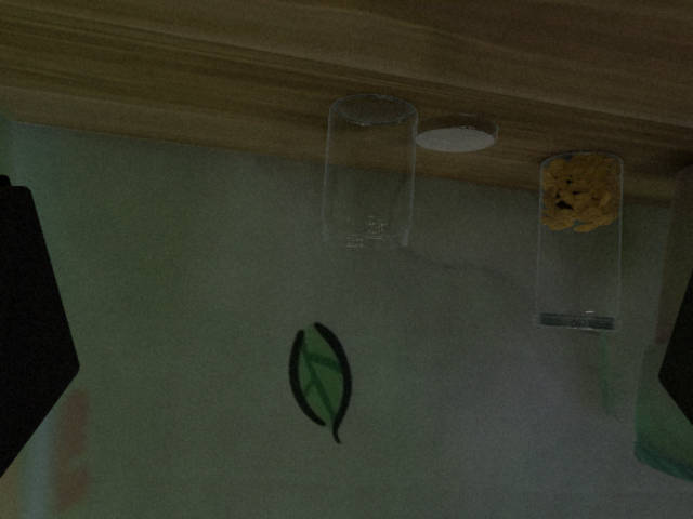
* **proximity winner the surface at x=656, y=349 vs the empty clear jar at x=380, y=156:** the empty clear jar at x=380, y=156
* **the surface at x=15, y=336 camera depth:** 60 millimeters
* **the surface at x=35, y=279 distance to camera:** 63 millimeters
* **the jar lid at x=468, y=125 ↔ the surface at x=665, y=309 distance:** 268 millimeters
